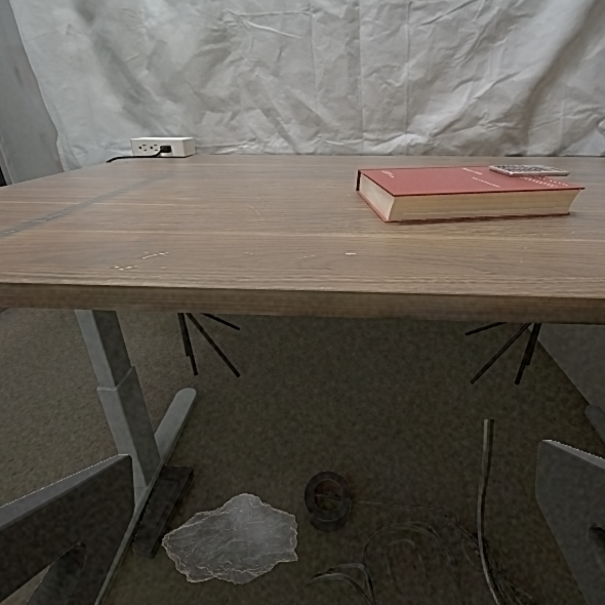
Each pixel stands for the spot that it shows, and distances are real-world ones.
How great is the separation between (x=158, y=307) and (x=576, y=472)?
10.45 inches

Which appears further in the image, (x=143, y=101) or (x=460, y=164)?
(x=143, y=101)

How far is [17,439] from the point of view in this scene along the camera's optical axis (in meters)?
1.259

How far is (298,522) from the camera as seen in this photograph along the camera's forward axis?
99.3 centimetres

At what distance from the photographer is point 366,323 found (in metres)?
1.681

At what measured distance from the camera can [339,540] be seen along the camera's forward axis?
95.2 cm

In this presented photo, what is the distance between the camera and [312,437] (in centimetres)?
119.0

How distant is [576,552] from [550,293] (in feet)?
0.703

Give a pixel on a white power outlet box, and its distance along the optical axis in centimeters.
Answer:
(163, 147), 80.9 centimeters

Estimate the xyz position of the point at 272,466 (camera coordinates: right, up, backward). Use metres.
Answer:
(-0.075, -0.451, -1.121)

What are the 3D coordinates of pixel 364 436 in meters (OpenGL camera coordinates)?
(0.218, -0.399, -1.179)

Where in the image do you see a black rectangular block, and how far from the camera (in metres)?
[153, 534], 0.964 metres

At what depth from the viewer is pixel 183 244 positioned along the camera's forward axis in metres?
0.329

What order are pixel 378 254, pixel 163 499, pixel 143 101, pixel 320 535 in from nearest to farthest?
1. pixel 378 254
2. pixel 143 101
3. pixel 320 535
4. pixel 163 499

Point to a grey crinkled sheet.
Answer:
(247,533)

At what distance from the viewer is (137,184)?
0.573 m

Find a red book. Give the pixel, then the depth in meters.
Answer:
(398, 186), 0.369 meters

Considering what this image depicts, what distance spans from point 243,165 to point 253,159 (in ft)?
0.321

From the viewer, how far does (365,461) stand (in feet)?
3.640

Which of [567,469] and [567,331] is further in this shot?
[567,331]

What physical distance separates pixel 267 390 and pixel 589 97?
135.9 centimetres
